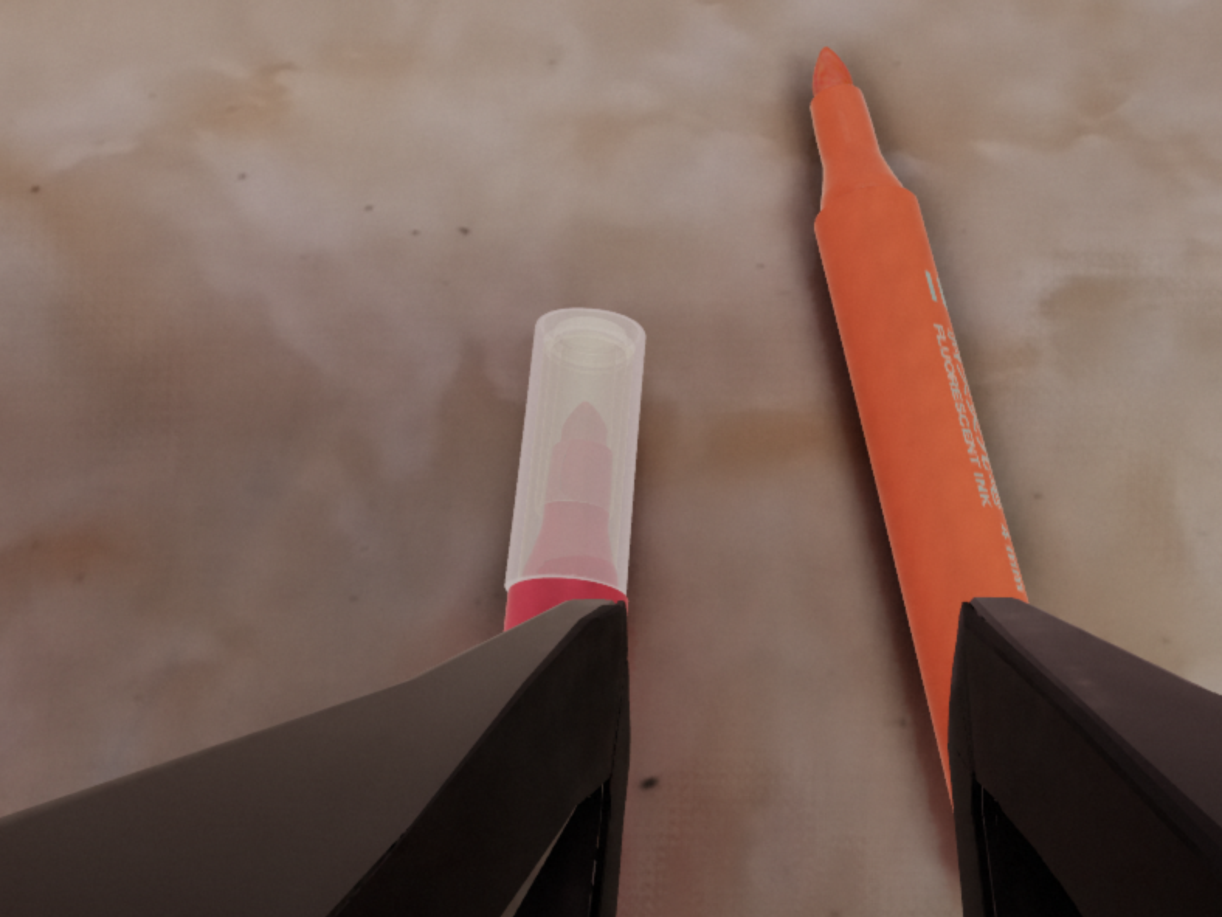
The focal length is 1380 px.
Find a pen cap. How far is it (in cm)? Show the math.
Location: (585, 442)
Edges: (521, 448), (635, 456)
Span in pixels = √((635 - 521)² + (456 - 448)²) = 114 px
Actual span ≈ 1.5 cm
Depth = focal length × actual span / span in pixels = 1380 × 1.5 / 114 = 18.2 cm
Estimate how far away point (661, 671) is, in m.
0.177
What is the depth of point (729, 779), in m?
0.173
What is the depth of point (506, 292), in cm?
19.6
